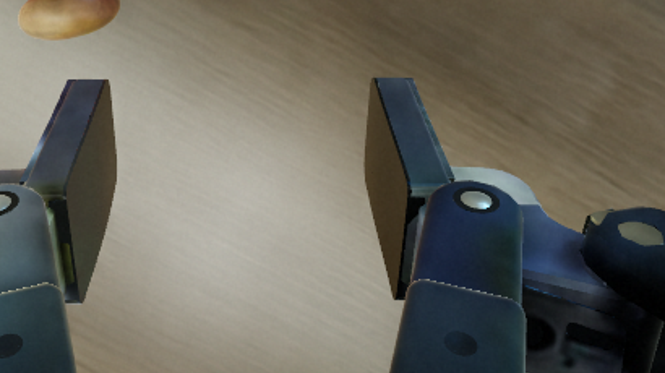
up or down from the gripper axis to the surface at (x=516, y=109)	down
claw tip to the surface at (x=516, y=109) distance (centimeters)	12.4
